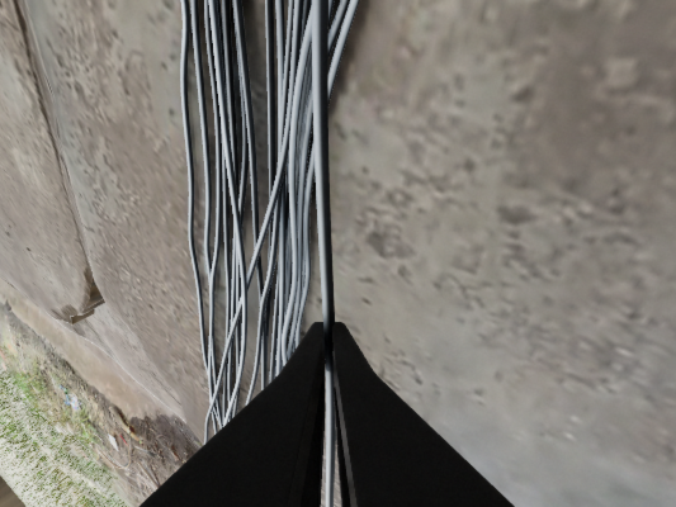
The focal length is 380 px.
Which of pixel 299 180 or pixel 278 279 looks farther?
pixel 278 279

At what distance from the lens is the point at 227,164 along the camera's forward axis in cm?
19.4

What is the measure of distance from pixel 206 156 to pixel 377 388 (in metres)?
0.189

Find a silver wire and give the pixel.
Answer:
(325,255)

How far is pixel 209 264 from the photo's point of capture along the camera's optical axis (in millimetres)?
268

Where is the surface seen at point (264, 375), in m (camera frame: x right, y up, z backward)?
(-0.052, -0.086, -0.272)

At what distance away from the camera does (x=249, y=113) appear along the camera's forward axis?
0.603 ft

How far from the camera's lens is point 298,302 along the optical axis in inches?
8.95

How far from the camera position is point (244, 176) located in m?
0.208

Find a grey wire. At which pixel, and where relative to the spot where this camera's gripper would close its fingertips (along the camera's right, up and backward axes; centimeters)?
[226,213], offset (-6.4, 4.9, -11.8)

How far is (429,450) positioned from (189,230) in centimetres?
24.1

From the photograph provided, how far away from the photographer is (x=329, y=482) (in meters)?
0.144

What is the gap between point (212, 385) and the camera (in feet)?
1.135

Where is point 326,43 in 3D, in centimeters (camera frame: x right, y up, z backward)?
(-0.2, 4.2, -7.6)

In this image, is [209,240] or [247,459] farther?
[209,240]

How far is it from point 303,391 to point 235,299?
207mm

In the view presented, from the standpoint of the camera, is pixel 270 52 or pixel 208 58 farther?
pixel 208 58

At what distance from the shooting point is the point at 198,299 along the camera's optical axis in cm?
29.4

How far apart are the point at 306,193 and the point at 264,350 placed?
0.403 ft
